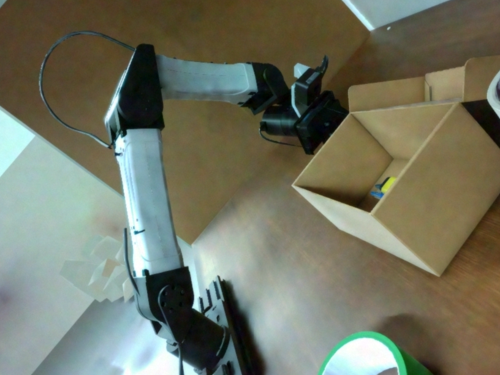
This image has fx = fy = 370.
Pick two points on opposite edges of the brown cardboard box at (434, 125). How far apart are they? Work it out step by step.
Actual span ≈ 21.2 cm
Edges: (366, 241), (475, 57)
Span in the image = √((475 - 366)² + (241 - 57)²) = 214 px
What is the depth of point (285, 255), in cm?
60.5
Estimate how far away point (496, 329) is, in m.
0.282
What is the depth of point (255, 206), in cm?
86.1
